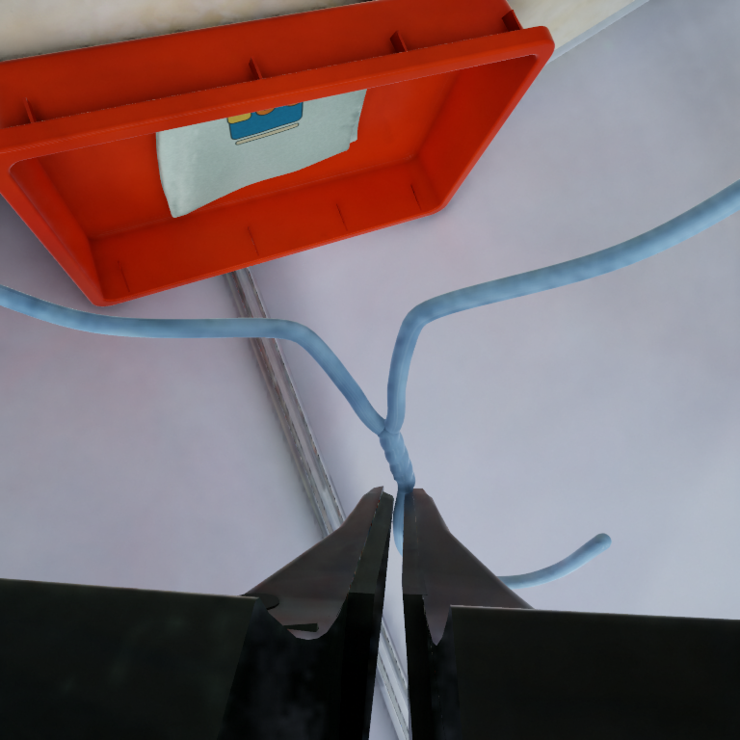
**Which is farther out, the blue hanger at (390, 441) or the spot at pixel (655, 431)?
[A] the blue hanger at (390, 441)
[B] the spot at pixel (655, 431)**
[B] the spot at pixel (655, 431)

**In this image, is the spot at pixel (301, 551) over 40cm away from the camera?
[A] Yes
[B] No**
[A] Yes

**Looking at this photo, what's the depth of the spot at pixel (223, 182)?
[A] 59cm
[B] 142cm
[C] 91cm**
[A] 59cm

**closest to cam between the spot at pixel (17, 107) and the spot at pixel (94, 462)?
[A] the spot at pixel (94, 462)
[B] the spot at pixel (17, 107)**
[B] the spot at pixel (17, 107)

